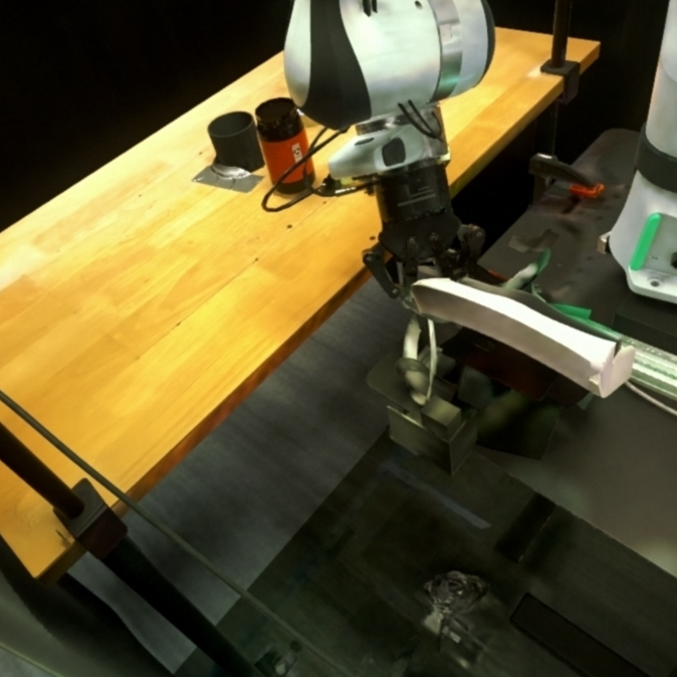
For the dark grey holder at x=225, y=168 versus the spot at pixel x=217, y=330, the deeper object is the dark grey holder at x=225, y=168.
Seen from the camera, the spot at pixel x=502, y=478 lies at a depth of 1.508 metres.
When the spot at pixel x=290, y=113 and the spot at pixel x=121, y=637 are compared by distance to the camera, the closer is the spot at pixel x=290, y=113.
